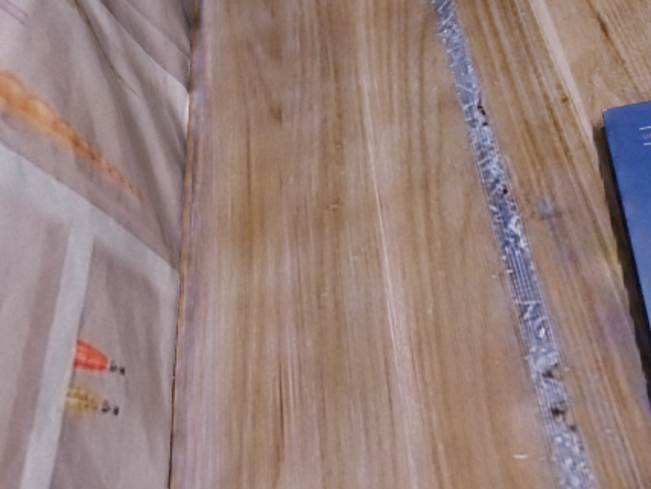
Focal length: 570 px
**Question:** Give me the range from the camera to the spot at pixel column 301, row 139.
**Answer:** Roughly 52.4 centimeters

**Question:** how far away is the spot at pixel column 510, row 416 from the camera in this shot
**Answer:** Roughly 35.0 centimeters

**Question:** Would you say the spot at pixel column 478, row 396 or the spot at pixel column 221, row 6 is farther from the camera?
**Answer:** The spot at pixel column 221, row 6

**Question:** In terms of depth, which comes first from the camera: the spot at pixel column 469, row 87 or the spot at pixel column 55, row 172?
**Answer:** The spot at pixel column 55, row 172

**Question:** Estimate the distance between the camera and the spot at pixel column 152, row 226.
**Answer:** Roughly 46.9 centimeters

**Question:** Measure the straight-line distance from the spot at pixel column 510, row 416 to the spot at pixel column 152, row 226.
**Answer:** Roughly 30.0 centimeters

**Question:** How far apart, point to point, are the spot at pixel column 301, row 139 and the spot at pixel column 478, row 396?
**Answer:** Roughly 27.8 centimeters

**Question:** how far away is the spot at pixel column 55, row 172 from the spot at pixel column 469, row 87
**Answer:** Roughly 31.1 centimeters

